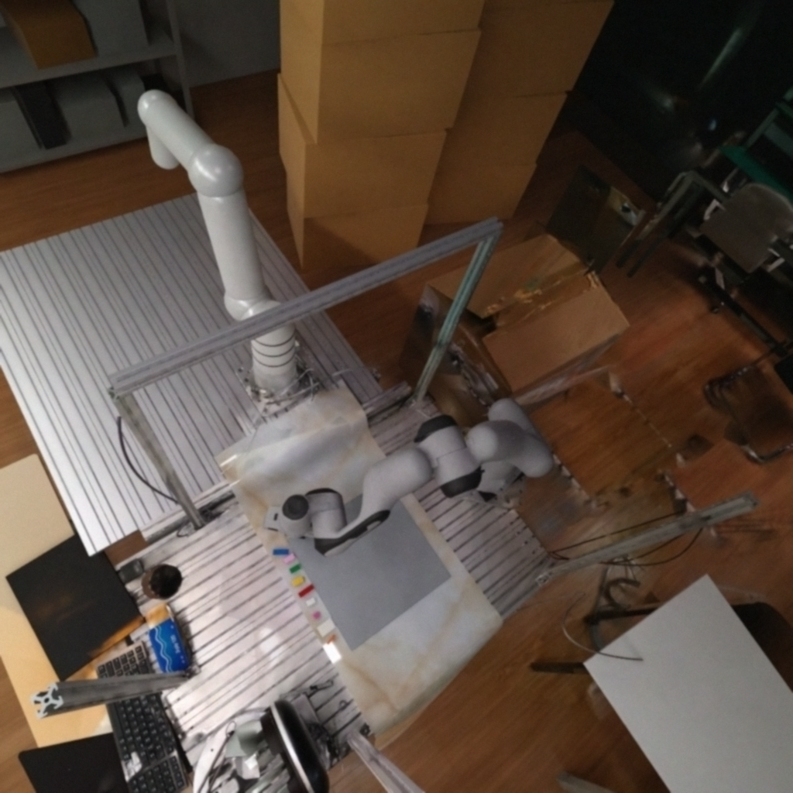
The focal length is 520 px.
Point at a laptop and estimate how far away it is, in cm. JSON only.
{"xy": [74, 632], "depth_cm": 141.9}
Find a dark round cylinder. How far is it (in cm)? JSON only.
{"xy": [159, 580], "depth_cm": 152.4}
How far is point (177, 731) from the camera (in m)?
1.372
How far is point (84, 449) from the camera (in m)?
1.590
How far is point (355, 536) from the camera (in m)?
1.357
